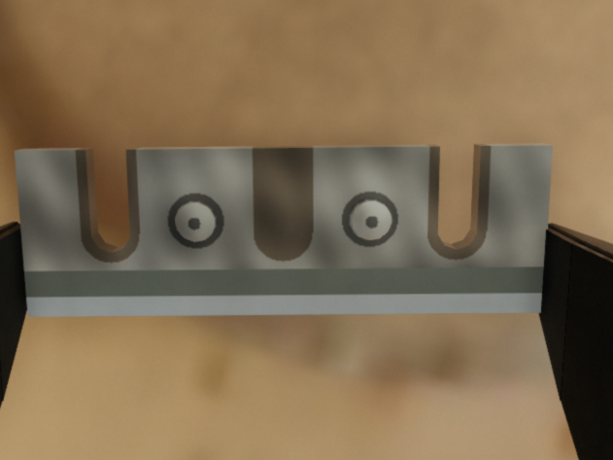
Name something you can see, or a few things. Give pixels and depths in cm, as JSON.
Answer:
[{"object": "grey slotted metal blade", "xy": [331, 254], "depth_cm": 10.9}]

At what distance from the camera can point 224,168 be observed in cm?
10.6

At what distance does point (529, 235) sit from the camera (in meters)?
0.109

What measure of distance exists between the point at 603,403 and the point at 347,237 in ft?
0.142

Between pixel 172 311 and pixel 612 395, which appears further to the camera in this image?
pixel 172 311

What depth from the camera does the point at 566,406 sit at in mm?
102

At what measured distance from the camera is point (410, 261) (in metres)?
0.110

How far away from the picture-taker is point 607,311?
0.090 metres

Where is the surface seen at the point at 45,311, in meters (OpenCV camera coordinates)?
(-0.043, 0.013, 0.110)

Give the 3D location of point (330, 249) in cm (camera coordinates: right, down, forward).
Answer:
(0.4, 0.3, 10.9)

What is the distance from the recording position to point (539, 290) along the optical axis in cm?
11.1

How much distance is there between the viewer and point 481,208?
4.26 inches

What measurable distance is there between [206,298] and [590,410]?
5.9 centimetres

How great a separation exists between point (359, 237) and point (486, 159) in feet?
0.077

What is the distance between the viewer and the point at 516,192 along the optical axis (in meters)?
0.108

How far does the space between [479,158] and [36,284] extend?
0.245 ft
